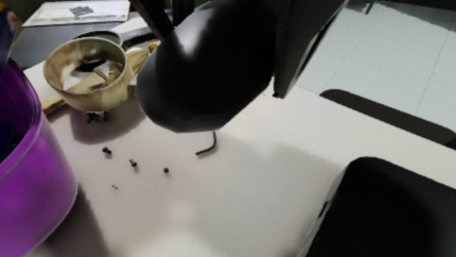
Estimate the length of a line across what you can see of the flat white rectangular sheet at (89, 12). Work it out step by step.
Actual span ≈ 26.4 cm
Endpoints: (32, 15), (129, 10)
Apparent span = √((129 - 32)² + (15 - 10)²) = 97 px
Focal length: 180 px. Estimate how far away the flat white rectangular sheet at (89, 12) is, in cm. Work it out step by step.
Depth = focal length · actual span / apparent span = 180 · 26.4 / 97 = 49.0 cm
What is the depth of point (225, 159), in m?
0.176
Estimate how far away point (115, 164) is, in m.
0.181
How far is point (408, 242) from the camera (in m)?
0.097
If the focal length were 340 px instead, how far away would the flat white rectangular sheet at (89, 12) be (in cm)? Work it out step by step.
Depth = focal length · actual span / apparent span = 340 · 26.4 / 97 = 92.5 cm
